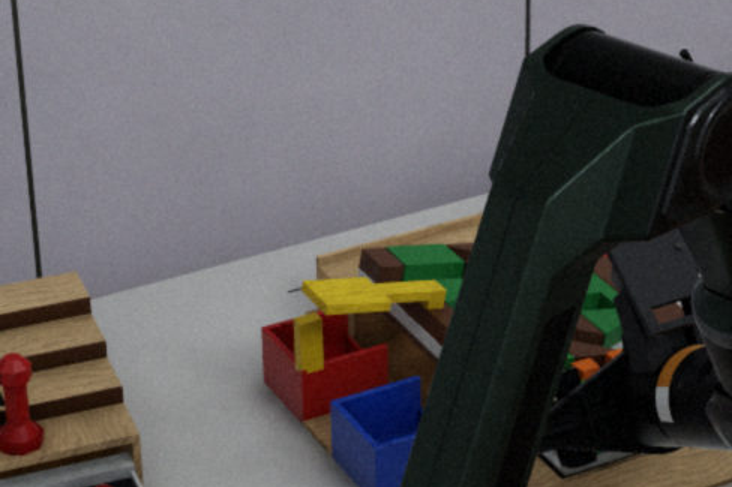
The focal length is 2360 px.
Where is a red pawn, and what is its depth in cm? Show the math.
Position in the image: (17, 375)
Endpoints: (22, 355), (22, 455)
Apparent span = 455 - 355 = 100 px
Real span ~ 6.3 cm
Distance = focal length * real span / apparent span = 2360 * 6.3 / 100 = 148.7 cm
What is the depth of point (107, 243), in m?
1.723
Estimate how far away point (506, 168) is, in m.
1.005
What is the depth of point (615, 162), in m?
0.997
